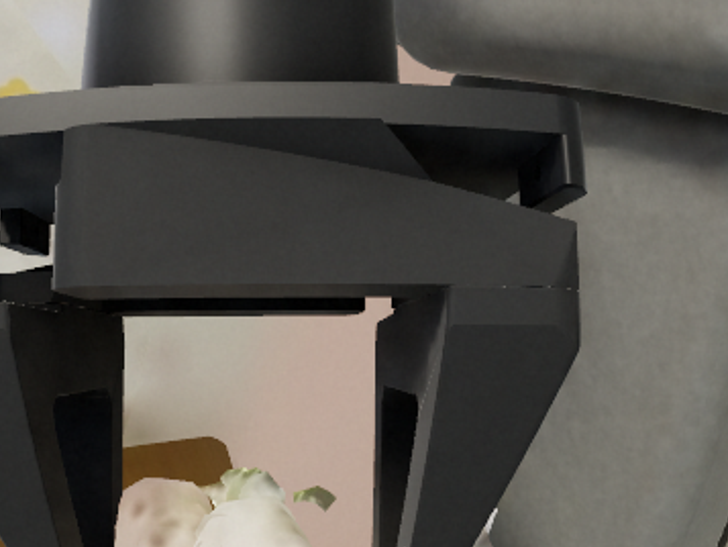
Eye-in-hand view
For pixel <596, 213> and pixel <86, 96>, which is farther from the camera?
Pixel <596, 213>.
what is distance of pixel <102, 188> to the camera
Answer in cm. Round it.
Pixel <102, 188> sits about 8 centimeters away.
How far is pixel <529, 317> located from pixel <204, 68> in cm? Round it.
Roughly 6 centimeters.
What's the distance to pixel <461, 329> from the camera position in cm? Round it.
The depth is 9 centimeters.
